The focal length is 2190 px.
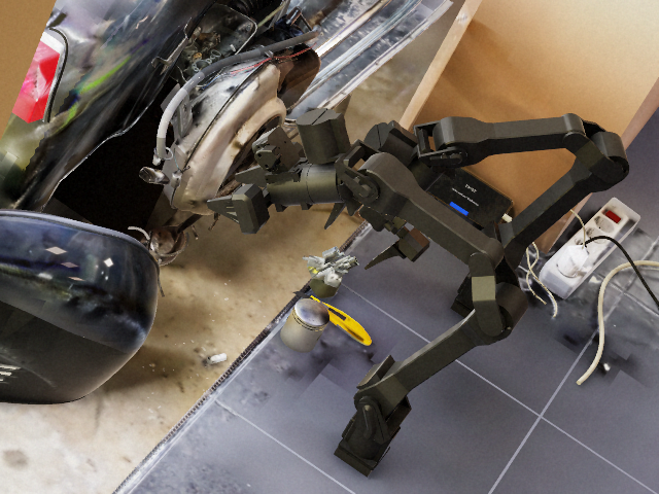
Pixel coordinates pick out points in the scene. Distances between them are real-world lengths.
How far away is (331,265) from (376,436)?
401mm

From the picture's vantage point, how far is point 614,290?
3840mm

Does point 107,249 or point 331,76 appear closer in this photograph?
point 107,249

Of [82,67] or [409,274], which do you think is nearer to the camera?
[82,67]

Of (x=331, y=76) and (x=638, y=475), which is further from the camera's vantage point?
(x=331, y=76)

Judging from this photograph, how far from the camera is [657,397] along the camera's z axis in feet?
12.04

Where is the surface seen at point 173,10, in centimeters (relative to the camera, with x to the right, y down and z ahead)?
(-22.7, -34.5, 319.1)

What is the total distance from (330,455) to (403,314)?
1.264ft

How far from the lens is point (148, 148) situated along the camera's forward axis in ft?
10.99

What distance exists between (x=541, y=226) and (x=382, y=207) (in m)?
0.55

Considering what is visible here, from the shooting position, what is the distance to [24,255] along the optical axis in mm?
3093

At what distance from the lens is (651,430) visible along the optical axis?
359.8cm

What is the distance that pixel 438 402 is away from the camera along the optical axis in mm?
3438

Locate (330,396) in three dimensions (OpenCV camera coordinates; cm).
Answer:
(0.1, 22.9, 334.9)

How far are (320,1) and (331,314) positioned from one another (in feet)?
2.40

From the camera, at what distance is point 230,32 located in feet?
11.31

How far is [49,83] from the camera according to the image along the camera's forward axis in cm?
311.7
